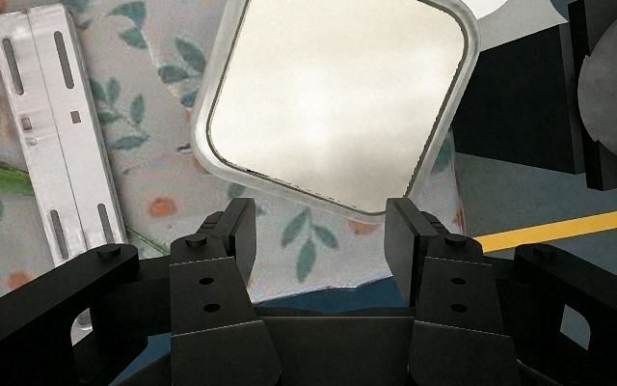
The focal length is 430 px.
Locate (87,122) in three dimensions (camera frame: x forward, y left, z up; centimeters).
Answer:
(36.3, 18.6, 6.0)

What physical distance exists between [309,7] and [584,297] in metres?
0.201

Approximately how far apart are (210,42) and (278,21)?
0.161 m

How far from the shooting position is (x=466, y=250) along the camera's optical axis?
0.323 feet

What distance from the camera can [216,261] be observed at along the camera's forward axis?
0.082m

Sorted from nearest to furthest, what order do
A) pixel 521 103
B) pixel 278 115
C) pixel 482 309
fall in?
pixel 482 309, pixel 278 115, pixel 521 103

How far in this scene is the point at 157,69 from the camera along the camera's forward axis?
376 mm

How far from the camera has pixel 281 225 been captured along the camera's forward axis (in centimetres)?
40.4

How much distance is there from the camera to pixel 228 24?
0.764ft

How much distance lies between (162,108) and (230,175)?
0.172 m

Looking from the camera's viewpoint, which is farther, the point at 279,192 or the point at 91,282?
the point at 279,192

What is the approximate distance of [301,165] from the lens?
0.248 metres

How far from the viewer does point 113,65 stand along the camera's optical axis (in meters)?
0.373

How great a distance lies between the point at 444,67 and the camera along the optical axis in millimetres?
243

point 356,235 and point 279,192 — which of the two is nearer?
point 279,192

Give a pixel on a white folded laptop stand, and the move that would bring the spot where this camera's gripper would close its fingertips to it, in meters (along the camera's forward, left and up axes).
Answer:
[79,153], offset (0.222, 0.198, 0.046)

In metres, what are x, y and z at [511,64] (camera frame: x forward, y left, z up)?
(0.481, -0.226, 0.144)

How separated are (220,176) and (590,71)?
332mm
